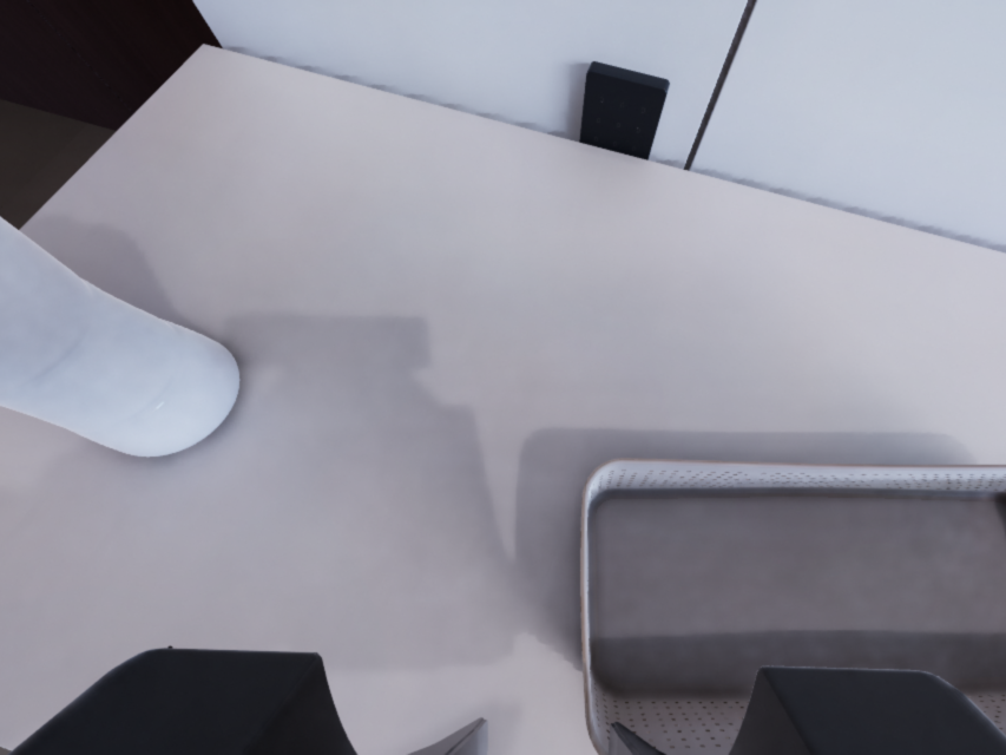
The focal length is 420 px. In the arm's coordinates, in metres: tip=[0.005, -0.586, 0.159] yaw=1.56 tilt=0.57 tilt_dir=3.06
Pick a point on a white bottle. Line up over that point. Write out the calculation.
White bottle: pixel (43, 359)
Where the gripper would land: (545, 674)
Offset right in the picture: about -0.176 m
Offset up in the picture: about 0.106 m
Picture right, in the arm's axes = (cos(yaw), sin(yaw)) = (cos(1.56), sin(1.56)) = (0.011, 1.000)
Picture up, in the arm's axes = (-sin(yaw), cos(yaw)) = (-1.000, 0.011)
Move = offset right * picture right + offset up * picture up = -0.176 * (0.011, 1.000) + 0.106 * (-1.000, 0.011) = (-0.108, -0.175) m
Target = tip + move = (0.005, -0.586) + (-0.108, -0.175) = (-0.103, -0.761) m
Length of the move = sqrt((-0.108)^2 + (-0.175)^2) = 0.206 m
Lined up to begin with (within 0.02 m)? 0.206 >= 0.02, so no
